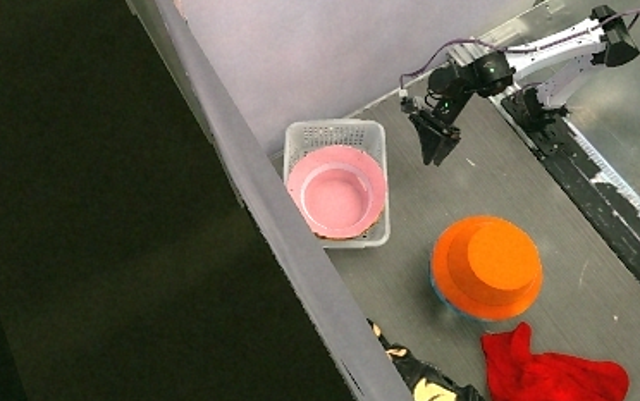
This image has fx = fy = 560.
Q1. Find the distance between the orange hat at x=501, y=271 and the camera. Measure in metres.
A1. 1.23 m

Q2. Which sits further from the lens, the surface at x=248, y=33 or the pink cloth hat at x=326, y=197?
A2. the pink cloth hat at x=326, y=197

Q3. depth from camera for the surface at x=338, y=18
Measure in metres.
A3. 1.24 m

